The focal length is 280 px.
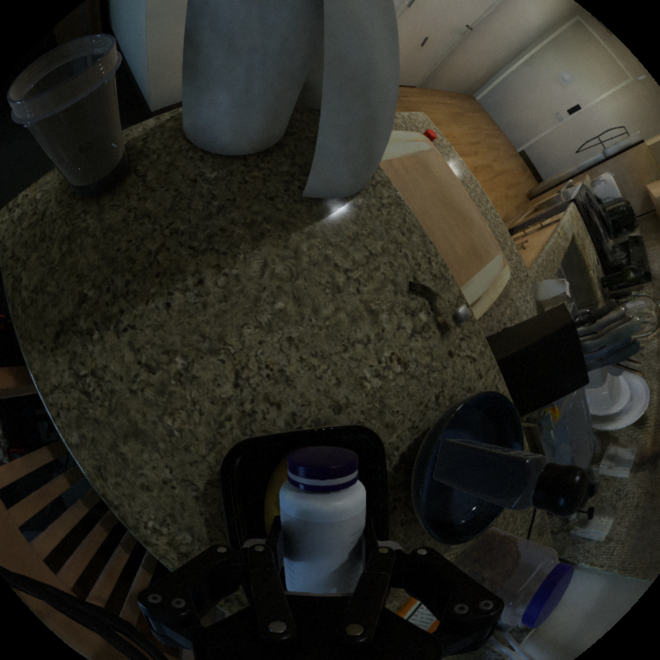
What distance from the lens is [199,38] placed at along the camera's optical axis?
0.123 meters

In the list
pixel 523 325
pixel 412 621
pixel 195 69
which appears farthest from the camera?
pixel 523 325

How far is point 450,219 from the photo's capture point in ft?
1.652

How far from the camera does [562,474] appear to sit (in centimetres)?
15.9

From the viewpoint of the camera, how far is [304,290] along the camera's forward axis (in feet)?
0.920

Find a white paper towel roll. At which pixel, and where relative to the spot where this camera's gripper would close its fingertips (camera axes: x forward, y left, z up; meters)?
(235, 82), offset (0.019, 0.078, 0.345)

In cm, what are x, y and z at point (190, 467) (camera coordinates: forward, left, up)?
(21.4, 12.7, -12.5)

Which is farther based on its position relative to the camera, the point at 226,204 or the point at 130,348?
the point at 226,204

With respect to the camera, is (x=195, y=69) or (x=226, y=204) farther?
(x=226, y=204)

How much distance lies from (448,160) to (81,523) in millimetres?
1983

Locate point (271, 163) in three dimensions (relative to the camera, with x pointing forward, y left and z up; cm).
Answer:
(28.9, 6.8, 19.6)

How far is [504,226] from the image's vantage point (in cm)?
64.3

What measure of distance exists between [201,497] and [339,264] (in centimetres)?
27.5

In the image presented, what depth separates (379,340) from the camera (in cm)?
30.3

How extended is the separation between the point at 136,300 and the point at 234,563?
0.746 ft

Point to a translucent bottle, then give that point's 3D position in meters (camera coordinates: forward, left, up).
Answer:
(473,474), at (0.240, -0.149, -0.150)

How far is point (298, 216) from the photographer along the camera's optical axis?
29.1 centimetres

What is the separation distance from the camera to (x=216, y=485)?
0.220 m

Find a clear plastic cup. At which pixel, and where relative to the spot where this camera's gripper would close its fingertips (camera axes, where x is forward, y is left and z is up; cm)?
(94, 154), offset (0.4, 20.9, 28.7)

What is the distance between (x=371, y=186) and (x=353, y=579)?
401 mm
